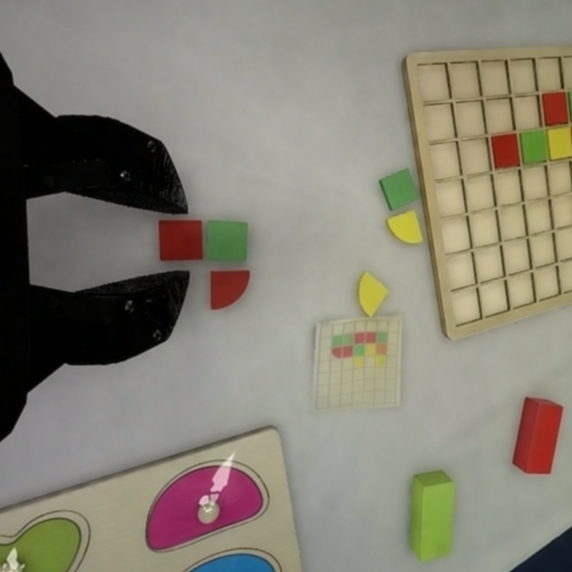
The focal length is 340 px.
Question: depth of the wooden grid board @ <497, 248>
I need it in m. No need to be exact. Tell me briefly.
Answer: 0.26 metres, roughly.

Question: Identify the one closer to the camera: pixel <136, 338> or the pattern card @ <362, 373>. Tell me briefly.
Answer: Pretty sure it's pixel <136, 338>.

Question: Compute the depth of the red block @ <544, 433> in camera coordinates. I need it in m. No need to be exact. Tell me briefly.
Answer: The camera is 0.29 metres from the red block @ <544, 433>.

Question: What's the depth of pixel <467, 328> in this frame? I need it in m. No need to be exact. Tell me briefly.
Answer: The camera is 0.26 metres from pixel <467, 328>.

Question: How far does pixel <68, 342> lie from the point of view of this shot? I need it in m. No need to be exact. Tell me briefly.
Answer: Around 0.11 metres.

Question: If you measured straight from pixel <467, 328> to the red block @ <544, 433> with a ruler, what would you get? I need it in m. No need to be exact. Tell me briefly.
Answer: Close to 0.12 metres.

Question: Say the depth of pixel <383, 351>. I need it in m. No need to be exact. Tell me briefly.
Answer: Roughly 0.25 metres.

